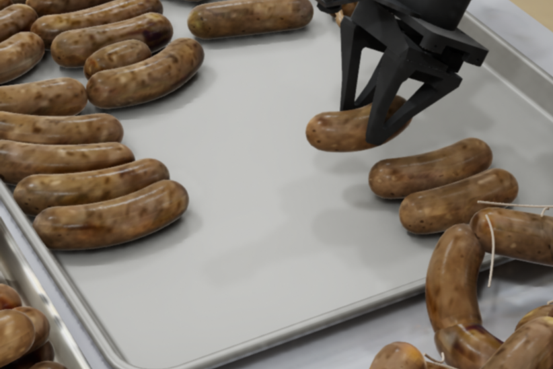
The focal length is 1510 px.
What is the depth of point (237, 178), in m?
1.148
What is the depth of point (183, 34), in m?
1.329
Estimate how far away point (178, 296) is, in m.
1.026
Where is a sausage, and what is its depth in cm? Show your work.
Location: (332, 135)
Endpoints: (337, 111), (344, 152)
Apparent size = √((344 − 337)² + (152 − 111)²) = 42 px
True size ≈ 3.1 cm
Distance from the camera = focal length × true size ÷ apparent size = 1510 × 3.1 ÷ 42 = 111.5 cm
